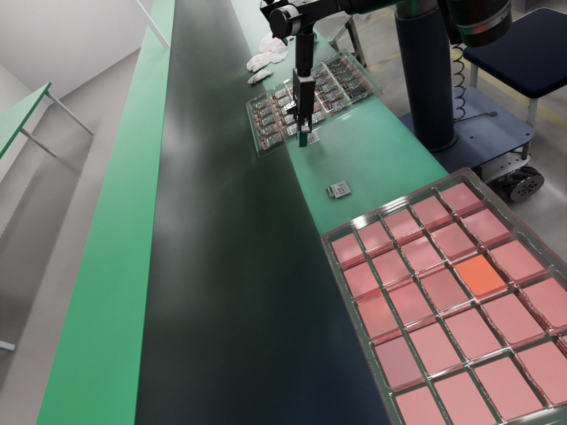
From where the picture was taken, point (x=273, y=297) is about 79 cm away.
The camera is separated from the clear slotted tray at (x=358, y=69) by 116 cm.
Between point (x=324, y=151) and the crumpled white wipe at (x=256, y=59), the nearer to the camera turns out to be point (x=324, y=151).
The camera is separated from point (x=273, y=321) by 75 cm.
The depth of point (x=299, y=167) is 103 cm.
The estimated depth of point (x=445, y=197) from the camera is 72 cm.
